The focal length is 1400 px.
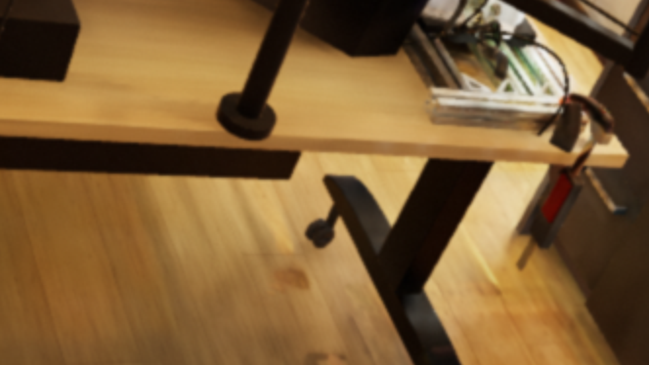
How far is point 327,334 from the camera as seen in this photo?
8.845ft

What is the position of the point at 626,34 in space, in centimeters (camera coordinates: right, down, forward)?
(61.4, -30.4, 281.8)

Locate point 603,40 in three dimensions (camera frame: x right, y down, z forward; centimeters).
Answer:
(27.9, -14.4, 139.2)

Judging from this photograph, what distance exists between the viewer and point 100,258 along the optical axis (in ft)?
8.730

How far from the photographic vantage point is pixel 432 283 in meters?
2.915

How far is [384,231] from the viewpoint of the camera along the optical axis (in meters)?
2.707

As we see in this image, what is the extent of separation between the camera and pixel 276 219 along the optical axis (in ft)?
9.553

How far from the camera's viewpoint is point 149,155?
190.1 cm

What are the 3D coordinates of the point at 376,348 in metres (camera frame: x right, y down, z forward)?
(0.100, 0.323, 2.710)

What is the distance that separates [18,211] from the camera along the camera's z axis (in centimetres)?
268.8

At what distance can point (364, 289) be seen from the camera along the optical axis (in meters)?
2.831

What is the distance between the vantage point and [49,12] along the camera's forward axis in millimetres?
1687
